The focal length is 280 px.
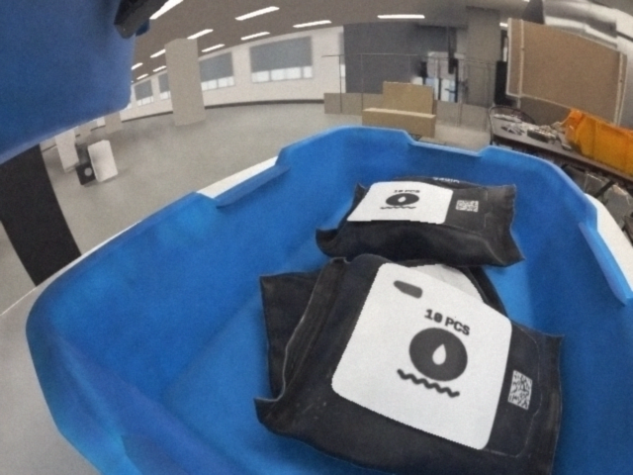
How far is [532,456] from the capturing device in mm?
62

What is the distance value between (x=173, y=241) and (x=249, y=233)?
5.7 cm

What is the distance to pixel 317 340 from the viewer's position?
0.10 metres

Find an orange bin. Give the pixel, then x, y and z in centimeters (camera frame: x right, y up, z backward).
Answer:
(611, 142), at (107.0, 34.6, -54.8)

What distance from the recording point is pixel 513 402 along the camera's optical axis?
0.07 metres

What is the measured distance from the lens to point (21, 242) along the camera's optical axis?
346 millimetres

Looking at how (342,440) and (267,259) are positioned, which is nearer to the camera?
(342,440)

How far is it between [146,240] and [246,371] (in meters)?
0.09

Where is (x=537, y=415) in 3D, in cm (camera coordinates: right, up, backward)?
(9.1, -7.3, -7.1)

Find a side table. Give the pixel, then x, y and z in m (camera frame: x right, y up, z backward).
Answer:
(513, 142), at (0.676, 0.324, -0.746)

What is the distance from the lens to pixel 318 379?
8.3 centimetres

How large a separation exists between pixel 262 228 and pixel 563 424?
209mm

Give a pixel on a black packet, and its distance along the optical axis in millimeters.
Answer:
[480, 387], 76 millimeters

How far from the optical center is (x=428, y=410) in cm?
7.2

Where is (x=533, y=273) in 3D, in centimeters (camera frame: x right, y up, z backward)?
(16.8, -2.8, -16.8)

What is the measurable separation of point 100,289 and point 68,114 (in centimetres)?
7.4

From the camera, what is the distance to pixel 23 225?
1.134ft

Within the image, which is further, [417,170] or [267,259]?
[417,170]

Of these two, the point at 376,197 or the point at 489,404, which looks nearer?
the point at 489,404

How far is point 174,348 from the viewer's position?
12.6cm
